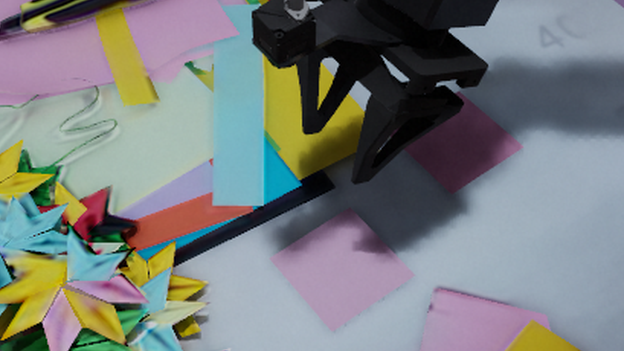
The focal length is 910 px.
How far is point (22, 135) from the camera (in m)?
0.706
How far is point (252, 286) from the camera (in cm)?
62.6
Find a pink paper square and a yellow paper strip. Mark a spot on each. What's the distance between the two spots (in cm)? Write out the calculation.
Pink paper square: at (328, 273), depth ~ 62.5 cm
Yellow paper strip: at (139, 83), depth ~ 72.0 cm
Offset in the image plane ~ 20.4 cm
Depth offset = 72.0 - 62.5 = 9.5 cm
Total distance = sqrt(offset in the image plane**2 + depth offset**2) = sqrt(20.4**2 + 9.5**2) = 22.5 cm
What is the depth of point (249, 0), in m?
0.780
